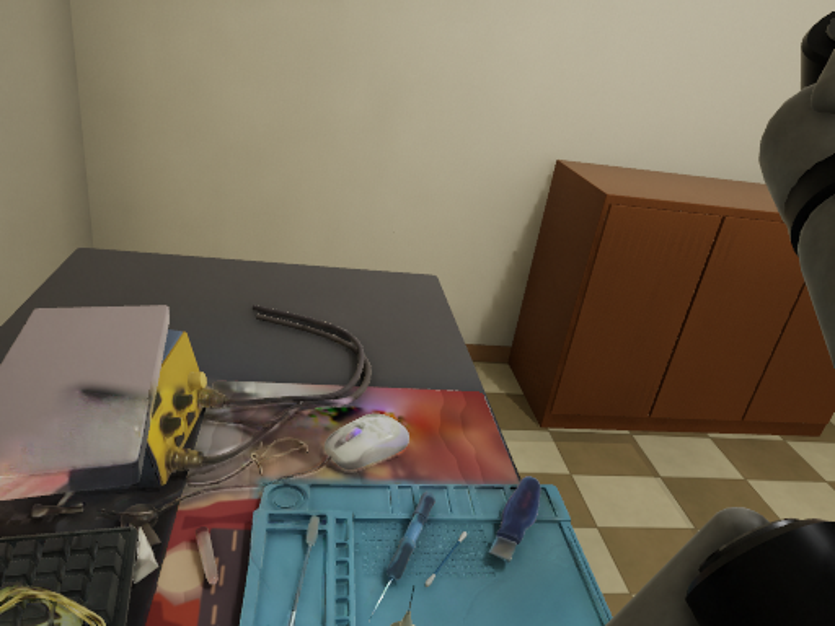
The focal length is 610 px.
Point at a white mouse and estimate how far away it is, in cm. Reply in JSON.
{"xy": [377, 431], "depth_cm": 66.4}
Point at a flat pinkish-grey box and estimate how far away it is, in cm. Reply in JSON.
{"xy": [90, 380], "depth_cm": 53.9}
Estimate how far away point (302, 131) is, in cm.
194.0
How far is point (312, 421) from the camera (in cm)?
70.9
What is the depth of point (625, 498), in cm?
181.2
